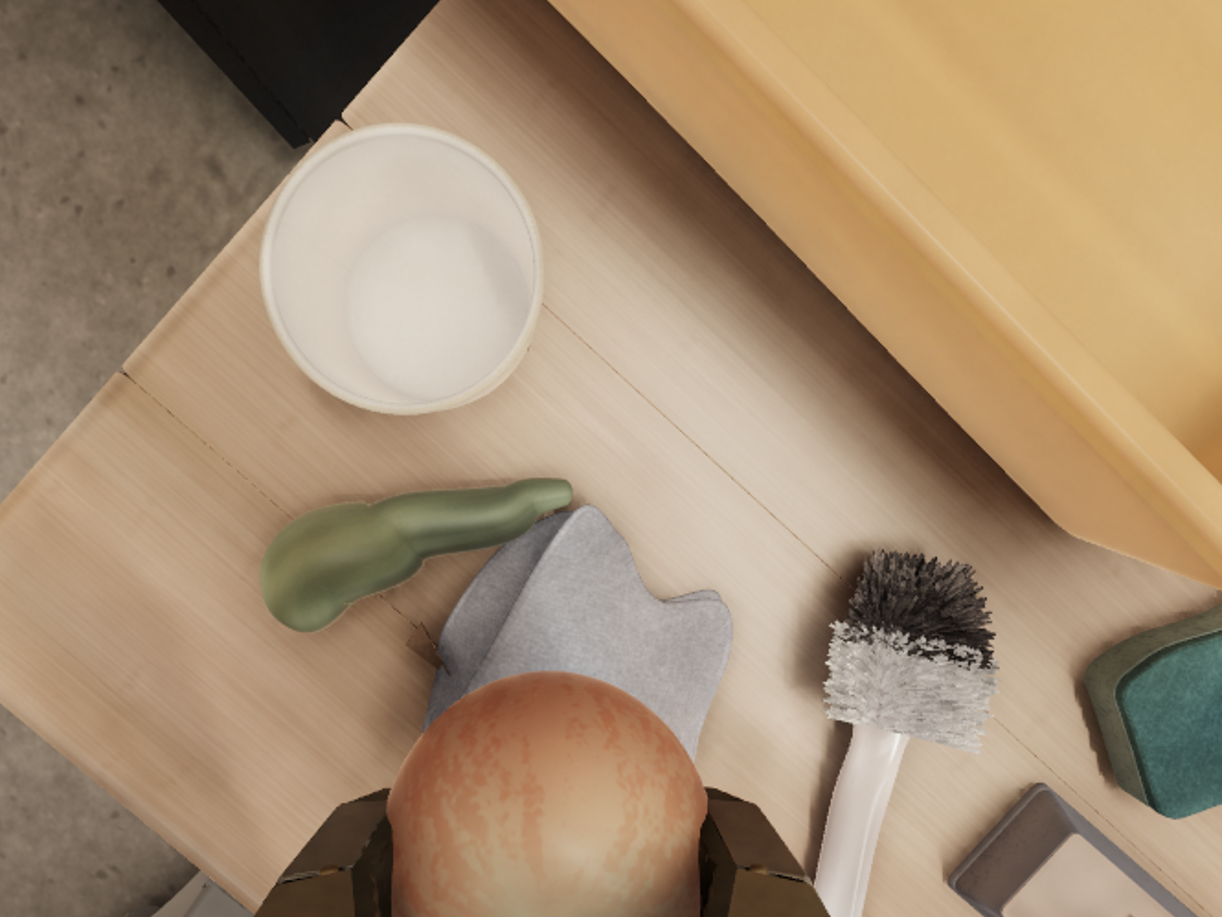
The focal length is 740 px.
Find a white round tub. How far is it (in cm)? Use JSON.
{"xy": [451, 237], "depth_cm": 31.8}
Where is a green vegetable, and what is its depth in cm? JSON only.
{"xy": [346, 554], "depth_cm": 28.9}
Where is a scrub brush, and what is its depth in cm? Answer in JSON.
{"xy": [899, 627], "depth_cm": 29.7}
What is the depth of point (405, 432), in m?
0.327
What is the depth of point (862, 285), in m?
0.280
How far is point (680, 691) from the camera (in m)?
0.323
